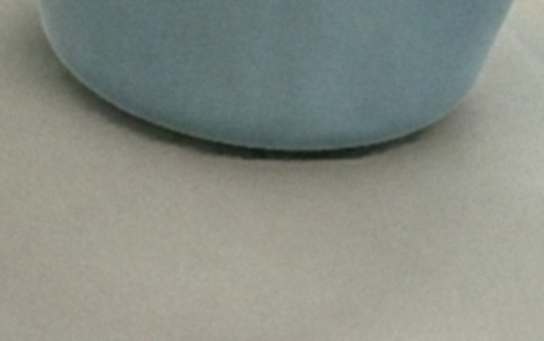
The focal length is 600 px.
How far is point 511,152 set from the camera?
0.397ft

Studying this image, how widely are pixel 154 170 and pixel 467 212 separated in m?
0.06

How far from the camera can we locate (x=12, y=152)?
104 mm

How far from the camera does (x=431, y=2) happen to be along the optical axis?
9.1 centimetres

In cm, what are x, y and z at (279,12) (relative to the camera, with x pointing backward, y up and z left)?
(-8.7, 2.3, -0.1)

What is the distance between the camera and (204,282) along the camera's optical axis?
86 millimetres

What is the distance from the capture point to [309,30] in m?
0.09

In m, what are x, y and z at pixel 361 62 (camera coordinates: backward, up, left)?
(-0.095, 0.017, -0.014)

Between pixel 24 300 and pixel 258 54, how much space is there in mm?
47

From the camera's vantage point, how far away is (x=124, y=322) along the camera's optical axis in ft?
0.26

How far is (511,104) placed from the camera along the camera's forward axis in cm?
13.8

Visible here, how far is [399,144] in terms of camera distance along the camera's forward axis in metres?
0.12

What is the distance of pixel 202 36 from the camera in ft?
0.30

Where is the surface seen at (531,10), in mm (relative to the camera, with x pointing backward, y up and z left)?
(-191, 53, -86)
